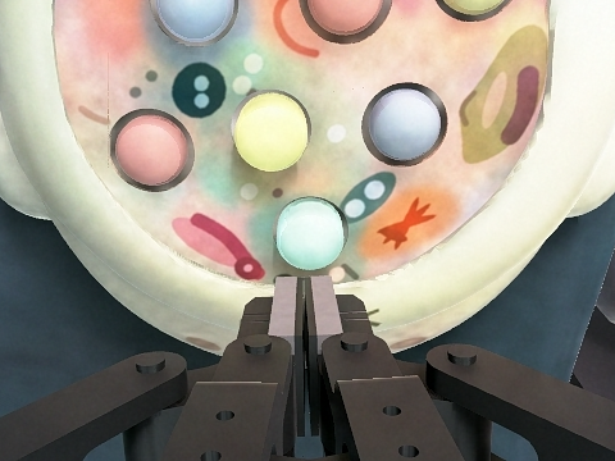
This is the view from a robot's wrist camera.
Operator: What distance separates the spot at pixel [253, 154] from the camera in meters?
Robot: around 0.182 m
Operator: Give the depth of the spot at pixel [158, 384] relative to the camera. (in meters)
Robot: around 0.103 m
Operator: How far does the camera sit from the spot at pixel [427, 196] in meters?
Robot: around 0.199 m
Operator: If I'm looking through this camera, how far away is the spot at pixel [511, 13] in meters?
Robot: around 0.177 m
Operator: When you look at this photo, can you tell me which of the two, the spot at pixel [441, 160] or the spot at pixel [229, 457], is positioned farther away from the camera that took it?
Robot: the spot at pixel [441, 160]
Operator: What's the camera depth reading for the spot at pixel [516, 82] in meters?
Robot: around 0.185 m
